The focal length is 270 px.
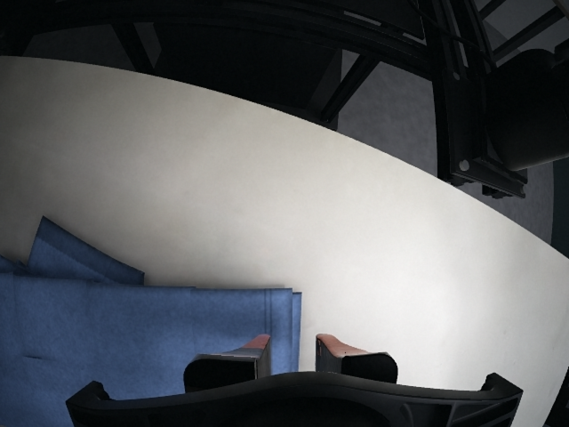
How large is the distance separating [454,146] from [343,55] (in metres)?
1.084

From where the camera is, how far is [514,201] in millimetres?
1172

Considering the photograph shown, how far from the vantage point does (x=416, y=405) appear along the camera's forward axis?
0.200 ft

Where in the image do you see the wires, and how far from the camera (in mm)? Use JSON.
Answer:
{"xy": [420, 13], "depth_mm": 229}

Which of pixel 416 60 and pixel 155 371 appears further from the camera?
pixel 416 60

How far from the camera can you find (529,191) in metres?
1.213

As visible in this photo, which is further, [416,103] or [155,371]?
[416,103]

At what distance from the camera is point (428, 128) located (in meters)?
1.095

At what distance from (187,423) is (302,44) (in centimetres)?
55.9

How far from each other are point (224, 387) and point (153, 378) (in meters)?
0.134

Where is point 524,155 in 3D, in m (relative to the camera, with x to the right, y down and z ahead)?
(0.199, -0.048, 0.160)

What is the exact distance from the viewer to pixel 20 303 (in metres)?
0.126

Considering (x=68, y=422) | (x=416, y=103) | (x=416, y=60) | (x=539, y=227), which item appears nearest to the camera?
(x=68, y=422)

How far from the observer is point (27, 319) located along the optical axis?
4.96 inches

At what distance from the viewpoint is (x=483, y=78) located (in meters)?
0.194

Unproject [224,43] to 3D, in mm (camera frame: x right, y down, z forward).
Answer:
(-123, -348, 471)

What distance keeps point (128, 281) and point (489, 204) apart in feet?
4.985

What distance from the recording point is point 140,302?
15.5 cm
